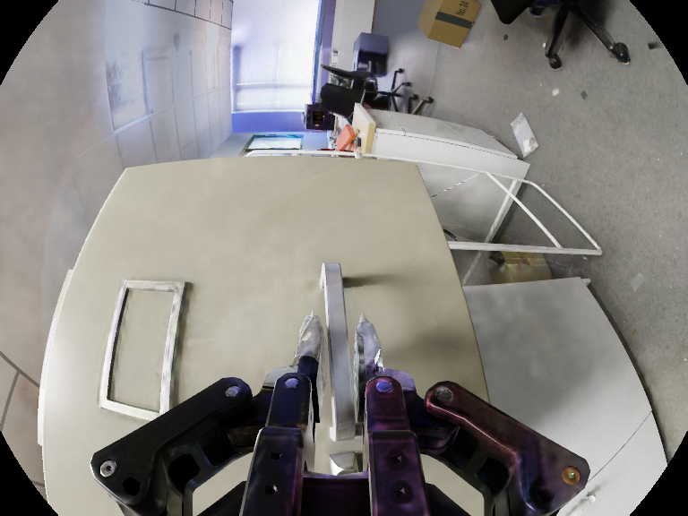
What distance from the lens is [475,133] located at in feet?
4.025

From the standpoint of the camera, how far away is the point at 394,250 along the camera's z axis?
0.596 feet

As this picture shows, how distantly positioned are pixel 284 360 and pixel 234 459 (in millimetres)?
67

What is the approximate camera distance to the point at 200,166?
208mm

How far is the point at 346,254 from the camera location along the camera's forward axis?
0.174m

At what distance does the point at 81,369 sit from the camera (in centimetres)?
9.9

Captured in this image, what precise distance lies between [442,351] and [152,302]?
0.183 metres

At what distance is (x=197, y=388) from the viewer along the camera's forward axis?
0.115 metres

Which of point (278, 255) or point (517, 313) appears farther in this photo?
point (517, 313)

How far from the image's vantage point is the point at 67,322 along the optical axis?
111mm

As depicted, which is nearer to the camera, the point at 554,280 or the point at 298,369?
the point at 298,369

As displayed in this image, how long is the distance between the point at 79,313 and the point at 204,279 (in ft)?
0.356

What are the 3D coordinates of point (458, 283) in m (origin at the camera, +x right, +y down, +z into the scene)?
(0.080, 0.018, 0.173)

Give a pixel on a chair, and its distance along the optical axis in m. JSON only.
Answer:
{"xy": [509, 9], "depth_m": 0.522}

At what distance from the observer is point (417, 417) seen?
0.224ft

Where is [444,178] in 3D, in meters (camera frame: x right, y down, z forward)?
(0.475, -0.373, 1.149)

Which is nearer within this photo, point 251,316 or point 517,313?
point 251,316

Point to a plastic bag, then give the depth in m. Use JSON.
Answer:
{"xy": [519, 125], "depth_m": 1.128}

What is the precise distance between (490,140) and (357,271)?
4.713 ft
